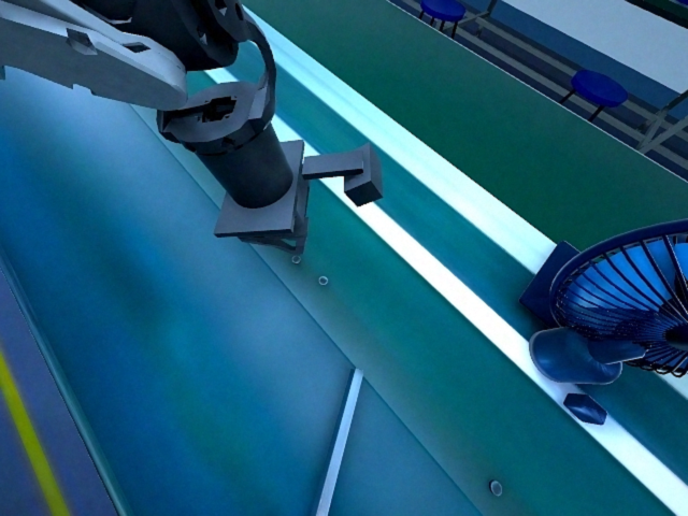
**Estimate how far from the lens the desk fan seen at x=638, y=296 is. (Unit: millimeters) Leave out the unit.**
243

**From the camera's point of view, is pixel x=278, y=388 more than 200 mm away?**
Yes

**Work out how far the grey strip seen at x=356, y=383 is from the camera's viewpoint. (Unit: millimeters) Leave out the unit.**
256

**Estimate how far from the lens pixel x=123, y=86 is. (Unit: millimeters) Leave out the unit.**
103

